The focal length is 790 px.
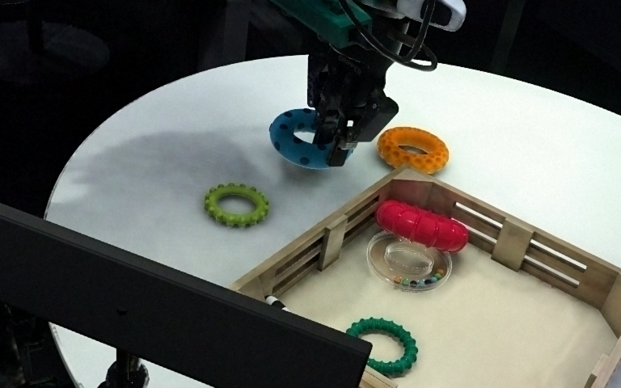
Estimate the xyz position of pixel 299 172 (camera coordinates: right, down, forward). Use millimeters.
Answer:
(-13, -25, 905)

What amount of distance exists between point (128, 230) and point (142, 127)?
0.662ft

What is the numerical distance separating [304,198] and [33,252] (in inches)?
22.97

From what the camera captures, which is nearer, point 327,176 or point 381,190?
point 381,190

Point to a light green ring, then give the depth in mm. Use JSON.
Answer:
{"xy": [231, 221], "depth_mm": 792}

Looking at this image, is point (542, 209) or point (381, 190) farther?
point (542, 209)

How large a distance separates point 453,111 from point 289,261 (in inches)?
18.85

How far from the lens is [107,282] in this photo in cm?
28.3

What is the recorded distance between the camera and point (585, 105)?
3.912ft

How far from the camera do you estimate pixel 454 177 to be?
952 mm

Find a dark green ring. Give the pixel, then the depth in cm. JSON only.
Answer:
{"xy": [392, 327], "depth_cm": 69.5}

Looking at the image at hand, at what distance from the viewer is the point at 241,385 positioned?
0.275 metres

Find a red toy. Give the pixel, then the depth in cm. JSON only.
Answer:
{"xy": [386, 216], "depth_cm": 77.3}

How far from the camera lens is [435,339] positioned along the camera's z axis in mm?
705

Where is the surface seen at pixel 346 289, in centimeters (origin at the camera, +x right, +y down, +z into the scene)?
(3.4, 9.0, 74.3)

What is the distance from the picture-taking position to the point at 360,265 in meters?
0.777

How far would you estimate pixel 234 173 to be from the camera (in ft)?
2.894

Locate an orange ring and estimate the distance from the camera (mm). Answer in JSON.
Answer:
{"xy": [386, 146], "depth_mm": 946}

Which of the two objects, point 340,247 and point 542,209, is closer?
point 340,247

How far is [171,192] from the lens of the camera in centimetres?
83.2

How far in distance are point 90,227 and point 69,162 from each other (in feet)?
0.383

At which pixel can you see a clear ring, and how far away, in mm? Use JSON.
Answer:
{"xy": [386, 269], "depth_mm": 748}
